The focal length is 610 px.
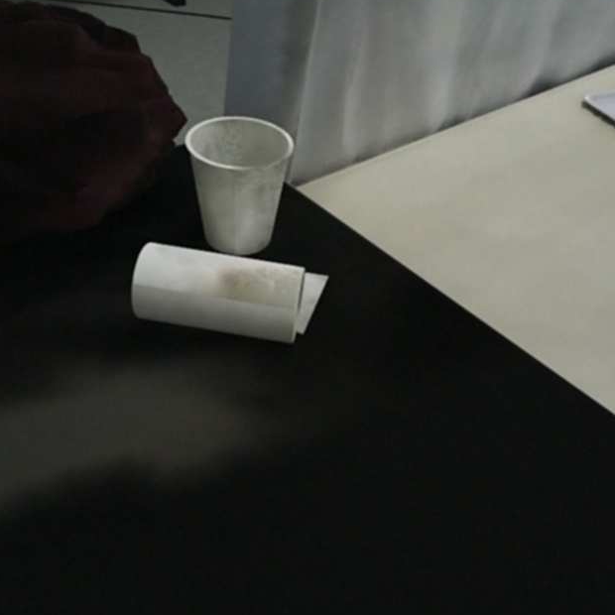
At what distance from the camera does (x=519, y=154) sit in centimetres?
87.9

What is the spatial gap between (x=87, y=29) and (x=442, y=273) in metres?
0.407

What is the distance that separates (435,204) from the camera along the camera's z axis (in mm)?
757

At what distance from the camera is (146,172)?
16.86 inches

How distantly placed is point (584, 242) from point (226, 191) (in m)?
0.494

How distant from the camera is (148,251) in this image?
38.4cm

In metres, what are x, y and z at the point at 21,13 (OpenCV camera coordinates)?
(-0.192, -0.198, 0.414)

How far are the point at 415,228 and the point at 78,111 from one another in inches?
17.67

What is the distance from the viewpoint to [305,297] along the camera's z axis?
0.438 meters

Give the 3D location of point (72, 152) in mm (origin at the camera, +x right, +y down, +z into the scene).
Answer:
(-138, -92, 361)

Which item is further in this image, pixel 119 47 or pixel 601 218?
pixel 601 218

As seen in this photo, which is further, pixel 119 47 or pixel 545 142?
pixel 545 142

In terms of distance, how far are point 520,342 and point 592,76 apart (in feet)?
2.593

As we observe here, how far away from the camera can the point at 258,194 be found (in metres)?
0.429

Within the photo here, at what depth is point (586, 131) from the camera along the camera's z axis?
0.959 meters

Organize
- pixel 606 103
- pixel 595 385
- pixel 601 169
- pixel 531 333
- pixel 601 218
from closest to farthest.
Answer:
pixel 595 385 < pixel 531 333 < pixel 601 218 < pixel 601 169 < pixel 606 103

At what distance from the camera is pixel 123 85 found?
0.402 meters
